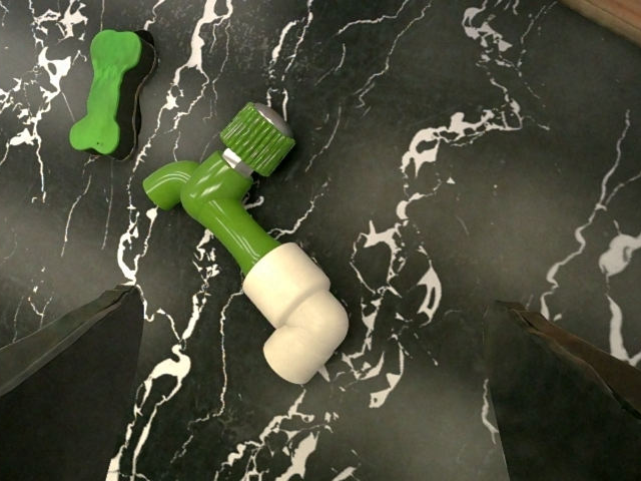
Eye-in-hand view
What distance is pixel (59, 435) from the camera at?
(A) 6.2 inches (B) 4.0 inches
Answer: (B)
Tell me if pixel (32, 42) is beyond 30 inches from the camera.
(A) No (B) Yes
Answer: (A)
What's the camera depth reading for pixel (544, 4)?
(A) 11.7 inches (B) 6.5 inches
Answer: (A)
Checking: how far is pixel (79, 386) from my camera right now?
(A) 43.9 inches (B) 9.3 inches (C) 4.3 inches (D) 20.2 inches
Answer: (C)
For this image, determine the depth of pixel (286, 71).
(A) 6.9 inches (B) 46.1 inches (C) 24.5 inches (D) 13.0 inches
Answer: (D)
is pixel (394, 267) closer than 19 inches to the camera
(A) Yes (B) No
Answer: (A)
